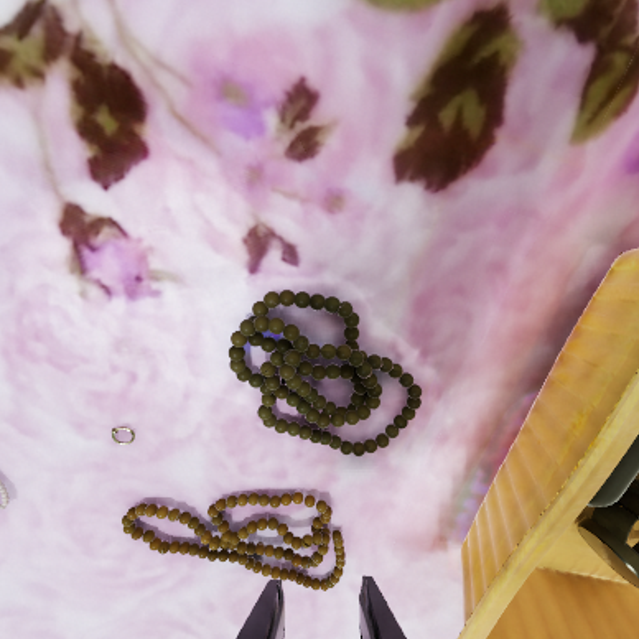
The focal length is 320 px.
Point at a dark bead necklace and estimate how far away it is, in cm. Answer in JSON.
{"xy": [354, 414], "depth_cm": 17.8}
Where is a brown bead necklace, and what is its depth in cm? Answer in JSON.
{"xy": [237, 545], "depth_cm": 21.3}
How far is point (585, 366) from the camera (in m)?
0.153
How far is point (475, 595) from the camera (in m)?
0.183
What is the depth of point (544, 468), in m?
0.160
